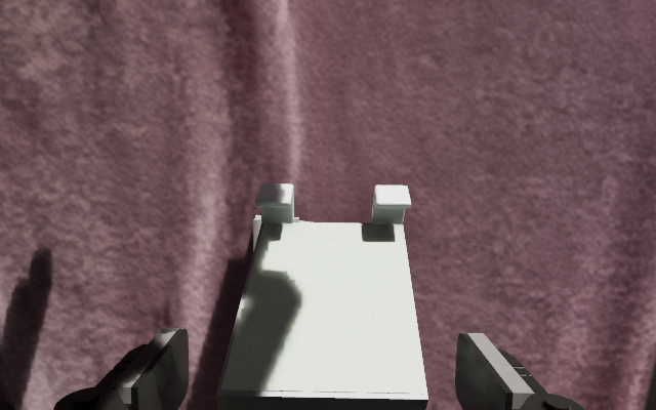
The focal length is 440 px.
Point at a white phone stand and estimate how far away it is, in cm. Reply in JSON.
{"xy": [325, 317], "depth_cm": 15.0}
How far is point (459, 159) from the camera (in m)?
0.21
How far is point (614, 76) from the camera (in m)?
0.20
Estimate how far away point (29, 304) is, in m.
0.21
